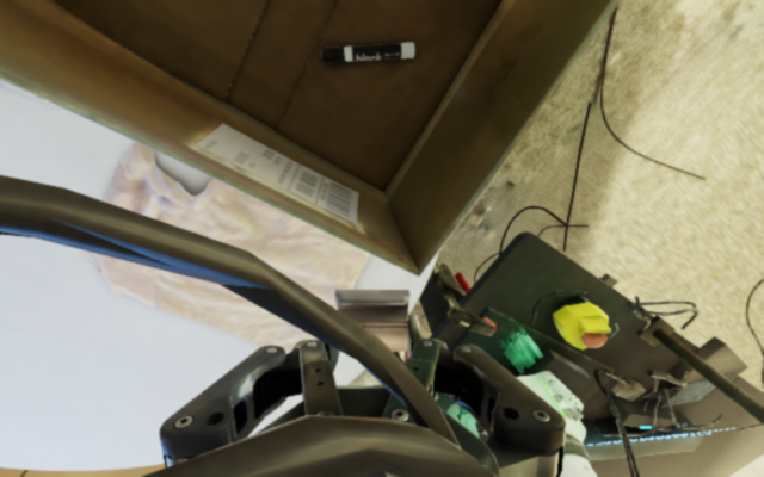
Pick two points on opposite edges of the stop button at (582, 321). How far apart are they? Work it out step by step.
Actual size ≈ 8.1 cm
Edges: (565, 339), (597, 307)
Size in pixels = √((597 - 565)² + (339 - 307)²) = 45 px
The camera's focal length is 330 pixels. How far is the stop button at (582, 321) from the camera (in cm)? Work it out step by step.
Distance from the camera = focal length · actual size / size in pixels = 330 · 8.1 / 45 = 59.4 cm
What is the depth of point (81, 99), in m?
0.223
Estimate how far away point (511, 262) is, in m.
0.593
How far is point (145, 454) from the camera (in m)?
0.729
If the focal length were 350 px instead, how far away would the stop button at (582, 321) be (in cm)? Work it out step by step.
Distance from the camera = focal length · actual size / size in pixels = 350 · 8.1 / 45 = 63.0 cm
